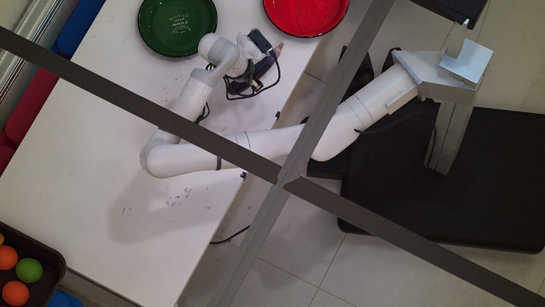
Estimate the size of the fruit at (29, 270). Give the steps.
Physical size ≈ 7.2 cm
Opposite edges: (15, 270), (42, 270)
Size in pixels = 42 - 15 = 27 px
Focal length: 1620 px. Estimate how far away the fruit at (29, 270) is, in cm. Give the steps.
Distance from the camera = focal length * physical size / size in pixels = 1620 * 7.2 / 27 = 432.0 cm
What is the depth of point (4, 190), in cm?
446.5
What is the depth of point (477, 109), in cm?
497.8
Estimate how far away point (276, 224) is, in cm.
499.1
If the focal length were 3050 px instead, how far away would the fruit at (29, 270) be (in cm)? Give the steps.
Distance from the camera = focal length * physical size / size in pixels = 3050 * 7.2 / 27 = 813.3 cm
